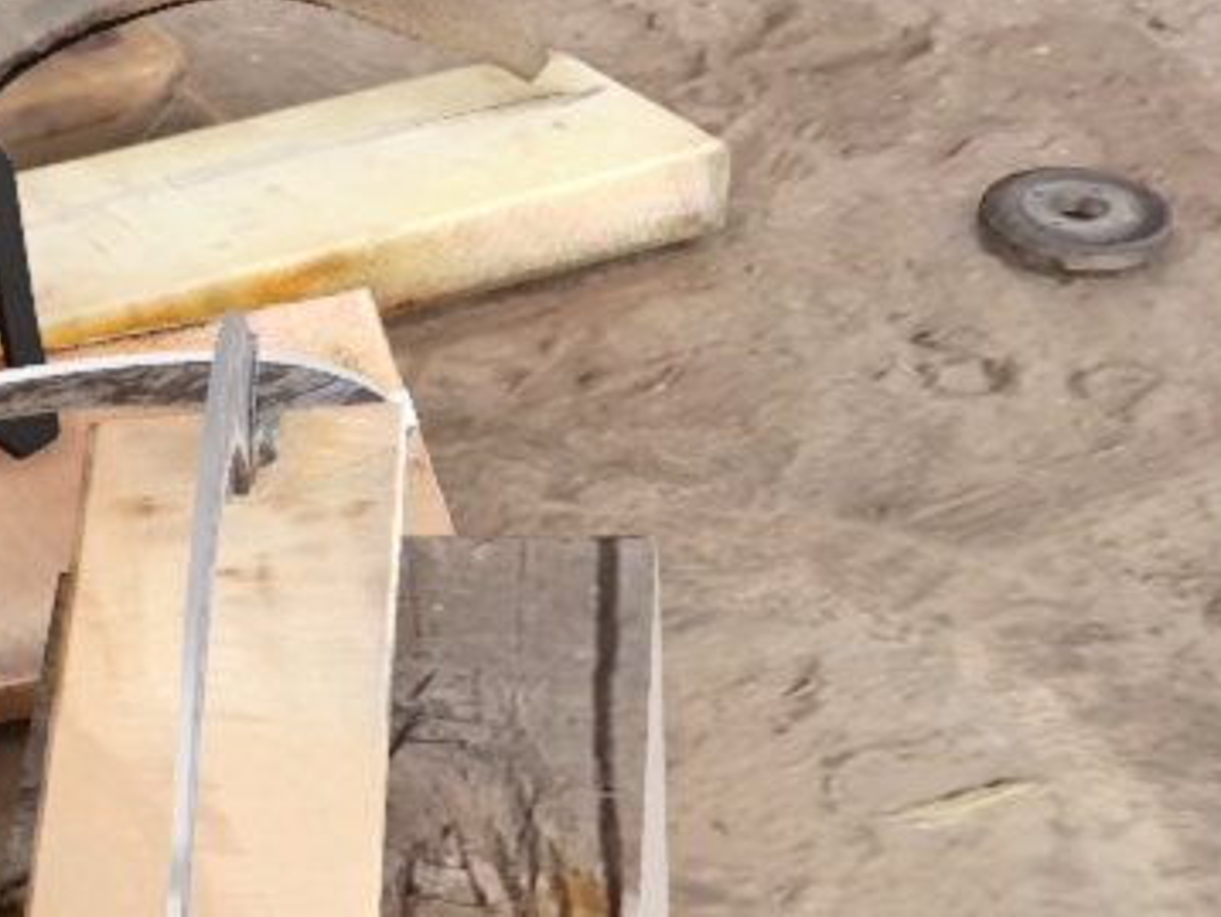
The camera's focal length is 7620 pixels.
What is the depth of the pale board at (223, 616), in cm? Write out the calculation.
True size ≈ 8.0 cm
Edge pixels: (65, 608), (394, 626)
Size in pixels = √((394 − 65)² + (626 − 608)²) = 329 px
Distance from the camera = focal length × true size ÷ size in pixels = 7620 × 8.0 ÷ 329 = 185.3 cm
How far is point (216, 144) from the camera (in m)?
2.27
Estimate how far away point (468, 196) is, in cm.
224.9
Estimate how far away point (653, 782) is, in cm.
184.8
